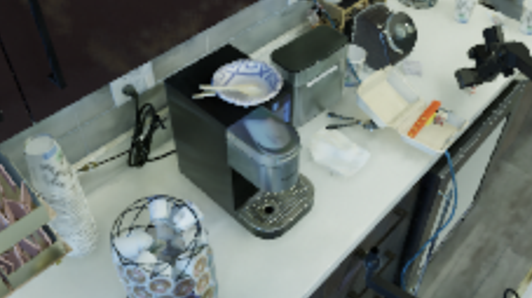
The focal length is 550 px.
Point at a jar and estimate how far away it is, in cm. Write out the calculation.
Location: (373, 36)
Endpoints: (366, 7), (391, 65)
Span in the image = sqrt((391 - 366)^2 + (65 - 7)^2) = 63 px
Physical span: about 20.5 cm
Distance from the camera = focal length * physical span / span in the image = 550 * 20.5 / 63 = 179.0 cm
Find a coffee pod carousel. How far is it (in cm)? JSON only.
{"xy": [153, 285], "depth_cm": 102.7}
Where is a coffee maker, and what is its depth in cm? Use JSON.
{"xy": [244, 158], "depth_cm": 117.2}
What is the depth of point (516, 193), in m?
2.61
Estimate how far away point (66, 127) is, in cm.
129.9
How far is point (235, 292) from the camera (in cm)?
125.5
